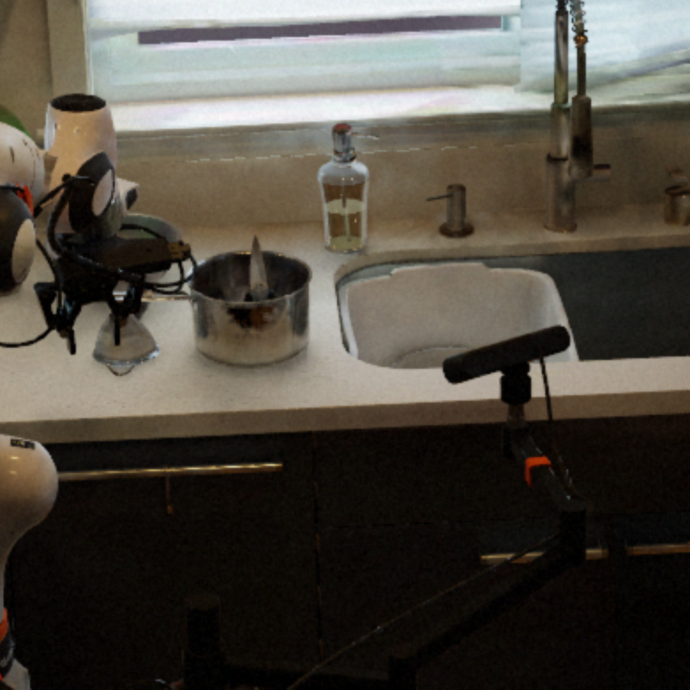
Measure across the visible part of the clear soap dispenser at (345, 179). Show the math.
Real size ≈ 18.6 cm
Edges: (337, 254), (351, 132)
Size in pixels = √((351 - 337)² + (254 - 132)²) = 123 px
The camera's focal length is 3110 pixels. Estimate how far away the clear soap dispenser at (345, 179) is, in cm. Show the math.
Distance = focal length × real size / size in pixels = 3110 × 18.6 / 123 = 470.3 cm
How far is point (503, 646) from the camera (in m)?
4.276
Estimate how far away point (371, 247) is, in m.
4.563
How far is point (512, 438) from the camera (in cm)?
336.0
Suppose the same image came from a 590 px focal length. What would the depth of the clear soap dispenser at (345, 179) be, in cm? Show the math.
Distance = focal length × real size / size in pixels = 590 × 18.6 / 123 = 89.2 cm
